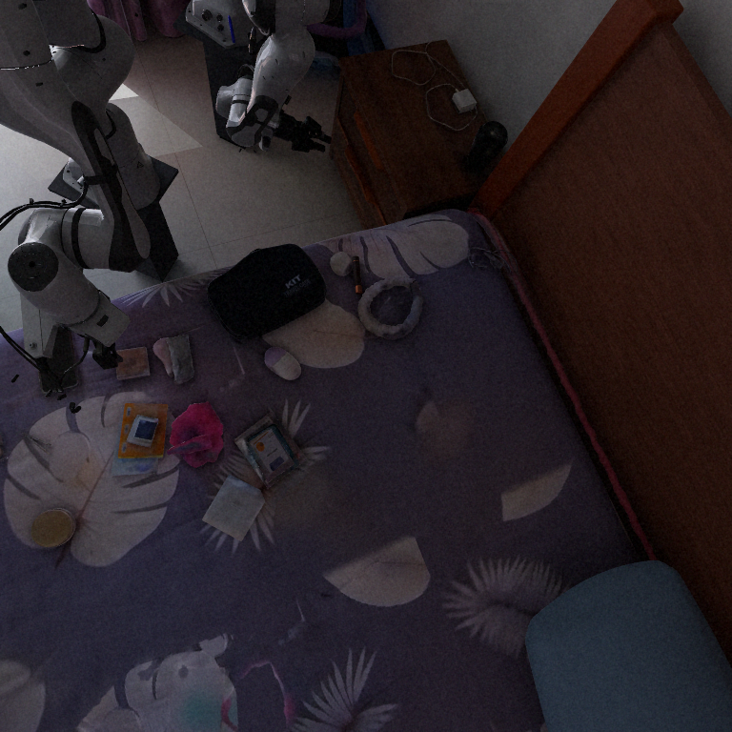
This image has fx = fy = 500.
If I drew a straight line from the black zip case located at (248,314) to the spot at (346,592), how long would it be in meters? Format: JSON

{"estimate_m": 0.668}

What depth would a depth sensor at the camera report for the black zip case located at (248,314) in meters? Format: JSON

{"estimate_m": 1.159}

What depth does the camera see the wooden drawer cabinet located at (341,136) at in meters? Format: JSON

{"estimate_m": 1.712}

The white paper located at (238,500): less than 2.7 m from camera? Format: JSON

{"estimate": true}

please estimate depth for the spot at (280,56)
Measure in meters. Format: JSON

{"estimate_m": 1.108}

